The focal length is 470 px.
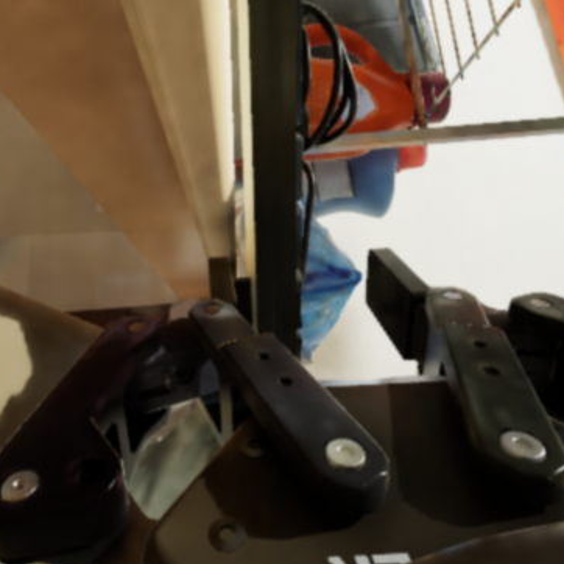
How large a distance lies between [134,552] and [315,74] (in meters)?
0.588

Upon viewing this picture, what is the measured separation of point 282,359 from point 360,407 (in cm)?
1.6

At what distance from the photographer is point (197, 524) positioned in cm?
6.8

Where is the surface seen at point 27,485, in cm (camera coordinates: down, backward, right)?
(3.0, -6.7, -3.9)

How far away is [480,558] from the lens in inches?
1.56

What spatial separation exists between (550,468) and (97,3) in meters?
0.159

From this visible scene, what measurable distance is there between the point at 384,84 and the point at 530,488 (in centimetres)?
61.3

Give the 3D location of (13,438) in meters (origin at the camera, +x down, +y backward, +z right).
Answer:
(0.026, -0.076, -0.046)

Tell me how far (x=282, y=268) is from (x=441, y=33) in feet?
3.418

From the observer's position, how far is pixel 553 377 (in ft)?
0.444

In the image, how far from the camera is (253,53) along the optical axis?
126mm

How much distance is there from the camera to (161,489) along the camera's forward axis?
0.737ft

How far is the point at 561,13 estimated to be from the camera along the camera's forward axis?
101.8 cm

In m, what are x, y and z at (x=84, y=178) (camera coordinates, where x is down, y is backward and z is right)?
(-0.061, -0.253, -0.117)

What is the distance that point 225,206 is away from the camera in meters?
0.144

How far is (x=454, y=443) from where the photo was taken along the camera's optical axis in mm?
86

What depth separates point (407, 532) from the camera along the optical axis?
7.0cm
